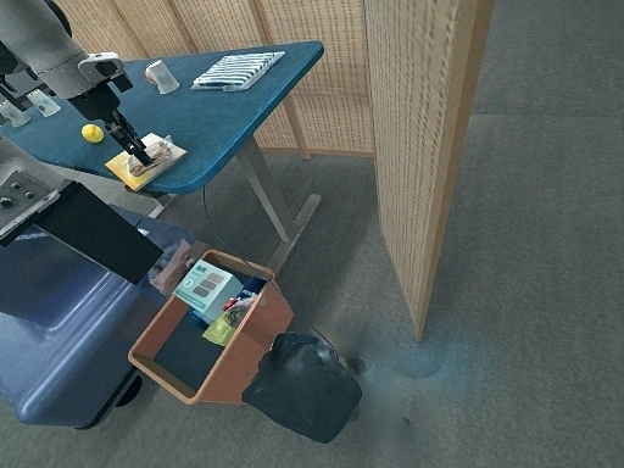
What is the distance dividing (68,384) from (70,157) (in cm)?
67.9

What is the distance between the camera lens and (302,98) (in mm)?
1422

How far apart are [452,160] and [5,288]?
1.169m

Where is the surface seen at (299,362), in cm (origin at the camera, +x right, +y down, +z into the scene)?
(-3.6, 36.1, 76.6)

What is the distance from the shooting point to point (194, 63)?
1.089m

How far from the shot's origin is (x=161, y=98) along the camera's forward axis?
94.5 centimetres

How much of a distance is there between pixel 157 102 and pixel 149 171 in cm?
43.1

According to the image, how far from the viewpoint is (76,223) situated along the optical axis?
73.3 centimetres

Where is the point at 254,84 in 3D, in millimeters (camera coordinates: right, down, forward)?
(-173, -447, 818)

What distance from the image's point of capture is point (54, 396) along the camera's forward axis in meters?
0.790

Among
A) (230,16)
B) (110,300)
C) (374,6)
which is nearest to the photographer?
(374,6)

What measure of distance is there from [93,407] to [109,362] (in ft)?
0.487

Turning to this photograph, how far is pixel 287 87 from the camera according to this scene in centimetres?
77.4

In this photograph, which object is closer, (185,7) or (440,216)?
(440,216)

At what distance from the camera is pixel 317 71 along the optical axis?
1.277 m

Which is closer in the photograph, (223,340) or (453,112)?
(453,112)

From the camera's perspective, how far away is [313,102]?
1419mm
